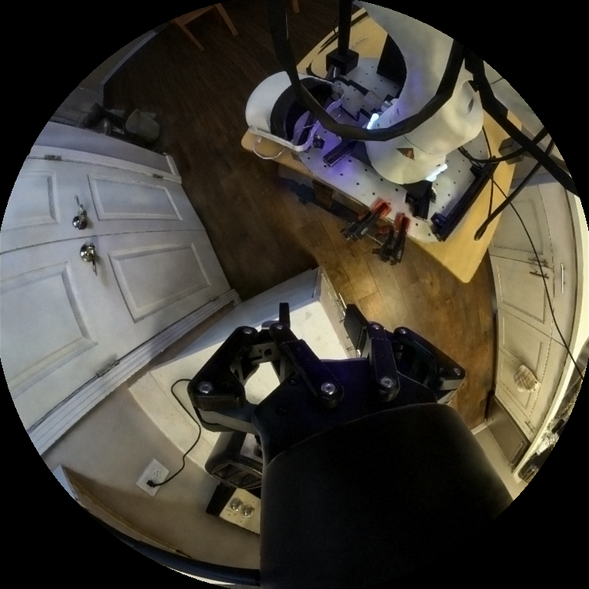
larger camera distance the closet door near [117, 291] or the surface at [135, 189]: The surface at [135, 189]
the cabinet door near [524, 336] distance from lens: 77 cm
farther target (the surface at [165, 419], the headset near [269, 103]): The surface at [165, 419]
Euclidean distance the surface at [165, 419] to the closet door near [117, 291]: 49 cm
